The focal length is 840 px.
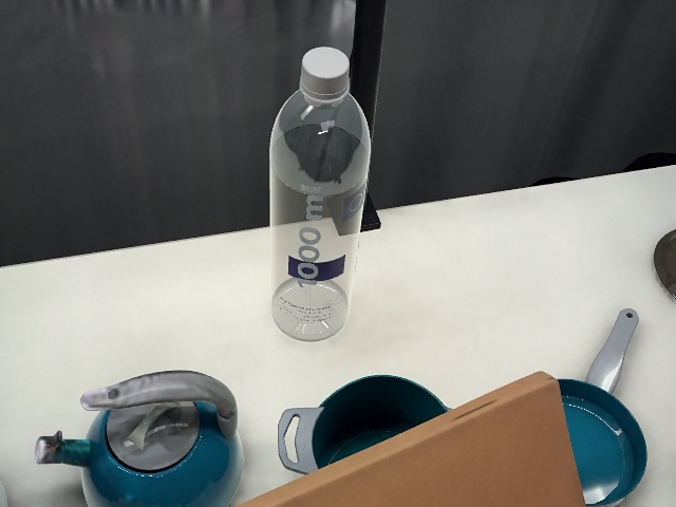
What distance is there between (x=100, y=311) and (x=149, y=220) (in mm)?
692

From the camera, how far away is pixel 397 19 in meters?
1.296

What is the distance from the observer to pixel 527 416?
1.935ft

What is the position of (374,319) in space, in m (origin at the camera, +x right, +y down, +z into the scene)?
(0.034, 0.061, 0.778)

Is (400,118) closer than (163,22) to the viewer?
No

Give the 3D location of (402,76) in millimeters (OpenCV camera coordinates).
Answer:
(107, -292, 1390)

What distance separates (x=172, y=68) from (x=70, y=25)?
147 mm

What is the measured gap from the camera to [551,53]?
1.469 m

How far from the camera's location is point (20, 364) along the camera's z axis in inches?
28.63

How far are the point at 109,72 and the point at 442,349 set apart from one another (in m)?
0.684

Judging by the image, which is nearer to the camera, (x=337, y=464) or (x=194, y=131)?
(x=337, y=464)

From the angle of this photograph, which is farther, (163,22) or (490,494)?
(163,22)

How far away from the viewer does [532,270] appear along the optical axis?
0.824m

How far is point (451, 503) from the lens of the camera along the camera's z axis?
576mm

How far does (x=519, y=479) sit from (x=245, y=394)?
0.811ft

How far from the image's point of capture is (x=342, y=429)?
2.289ft

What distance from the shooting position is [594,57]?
1.581 meters
